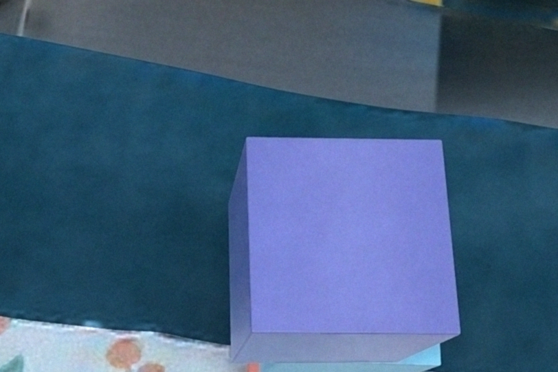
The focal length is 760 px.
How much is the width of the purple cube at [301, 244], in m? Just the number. 0.086
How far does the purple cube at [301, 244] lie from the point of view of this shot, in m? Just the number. 0.258
